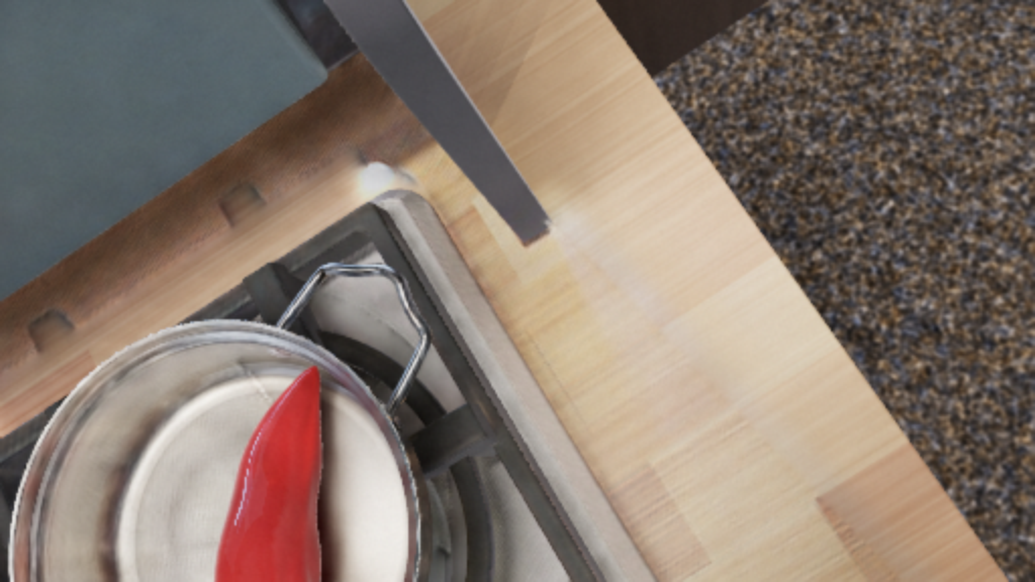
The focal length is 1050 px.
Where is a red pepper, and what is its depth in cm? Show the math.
Pixel: (288, 431)
Edges: (237, 473), (321, 473)
Size in the image = 321 - 237 = 84 px
True size ≈ 1.9 cm
Distance = focal length · true size / size in the image = 1050 · 1.9 / 84 = 23.8 cm
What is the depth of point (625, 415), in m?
0.282
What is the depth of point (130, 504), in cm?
27.0
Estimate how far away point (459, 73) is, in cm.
31.0
